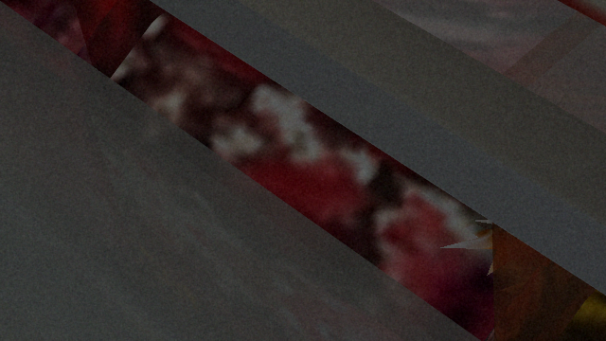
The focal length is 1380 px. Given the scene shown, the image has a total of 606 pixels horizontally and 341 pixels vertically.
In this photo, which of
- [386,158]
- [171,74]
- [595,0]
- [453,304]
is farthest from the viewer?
[171,74]

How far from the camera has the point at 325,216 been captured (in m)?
0.308

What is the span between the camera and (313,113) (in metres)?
0.321

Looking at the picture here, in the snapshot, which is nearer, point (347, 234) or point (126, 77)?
point (347, 234)

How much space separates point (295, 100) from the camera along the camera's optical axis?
0.324 metres

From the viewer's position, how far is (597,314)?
27.6 centimetres

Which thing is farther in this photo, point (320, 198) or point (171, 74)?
point (171, 74)

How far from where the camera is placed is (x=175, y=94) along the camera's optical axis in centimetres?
33.8

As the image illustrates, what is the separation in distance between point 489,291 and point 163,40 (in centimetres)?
11.1

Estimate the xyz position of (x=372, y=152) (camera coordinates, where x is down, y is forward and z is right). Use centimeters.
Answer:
(-0.4, 31.0, 1.6)

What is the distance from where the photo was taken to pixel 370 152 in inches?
12.23

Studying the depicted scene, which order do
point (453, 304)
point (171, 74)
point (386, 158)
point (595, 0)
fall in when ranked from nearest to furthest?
1. point (595, 0)
2. point (453, 304)
3. point (386, 158)
4. point (171, 74)

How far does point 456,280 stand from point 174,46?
0.099 m

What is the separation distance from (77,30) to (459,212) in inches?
4.59

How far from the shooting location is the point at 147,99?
13.40 inches

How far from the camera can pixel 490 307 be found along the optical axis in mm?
284

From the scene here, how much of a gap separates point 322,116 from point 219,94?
0.028 m

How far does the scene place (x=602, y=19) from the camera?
0.758 ft

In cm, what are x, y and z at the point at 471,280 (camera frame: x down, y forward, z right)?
(2.3, 28.8, 3.5)

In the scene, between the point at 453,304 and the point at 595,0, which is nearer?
the point at 595,0

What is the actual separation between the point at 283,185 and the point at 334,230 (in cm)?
1.8

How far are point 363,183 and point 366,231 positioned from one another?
0.012 m

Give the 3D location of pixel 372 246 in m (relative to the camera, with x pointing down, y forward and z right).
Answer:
(0.017, 0.301, 0.015)
